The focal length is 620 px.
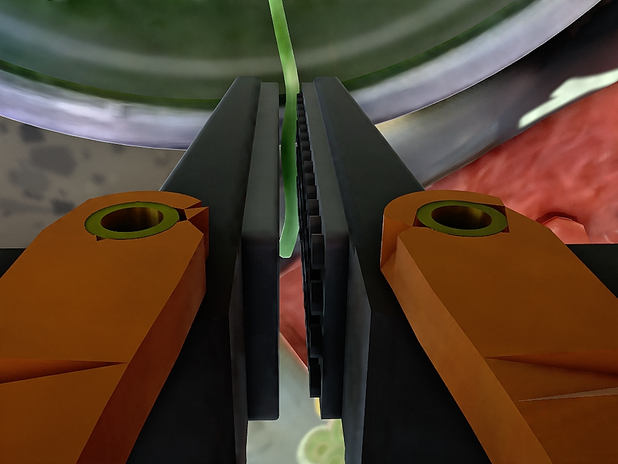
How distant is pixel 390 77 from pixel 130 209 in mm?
90

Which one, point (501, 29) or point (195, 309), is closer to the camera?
point (195, 309)

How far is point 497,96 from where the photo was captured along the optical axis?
0.138 meters

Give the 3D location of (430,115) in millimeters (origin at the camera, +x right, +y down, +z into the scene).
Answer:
(27, -26, 139)

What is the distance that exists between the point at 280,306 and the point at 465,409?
140mm

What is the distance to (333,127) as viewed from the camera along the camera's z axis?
0.078 metres

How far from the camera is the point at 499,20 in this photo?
120 mm

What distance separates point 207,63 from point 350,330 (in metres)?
0.096

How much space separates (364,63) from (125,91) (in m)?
0.048

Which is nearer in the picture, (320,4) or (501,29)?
(501,29)

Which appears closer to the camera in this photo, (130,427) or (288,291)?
(130,427)

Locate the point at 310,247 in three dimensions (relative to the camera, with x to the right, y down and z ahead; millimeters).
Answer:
(0, 1, 58)

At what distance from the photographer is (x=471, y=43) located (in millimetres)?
120

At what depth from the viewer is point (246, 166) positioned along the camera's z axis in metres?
0.065

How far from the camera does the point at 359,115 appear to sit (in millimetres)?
83

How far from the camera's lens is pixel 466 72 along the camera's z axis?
122mm

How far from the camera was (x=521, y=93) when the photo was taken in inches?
5.48

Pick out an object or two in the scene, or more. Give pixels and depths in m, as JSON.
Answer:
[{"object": "thin green stalk", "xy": [289, 155], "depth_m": 0.109}]
